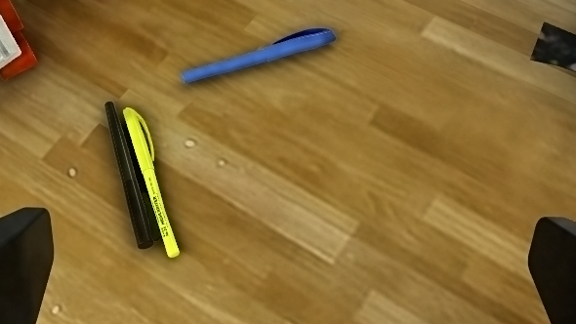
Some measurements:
Q: The black pen at (147, 232): nearer than 62 centimetres to the end effector's fingertips? Format: JSON
A: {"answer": true}
Q: From fingertips to the blue pen at (190, 77), what's the distance (cm)? A rough figure will do. Format: JSON
A: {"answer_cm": 43}
Q: Please say distance from gripper finger tip until the surface at (283, 234). Measure in cm. A rough figure will do. Format: JSON
A: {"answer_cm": 36}
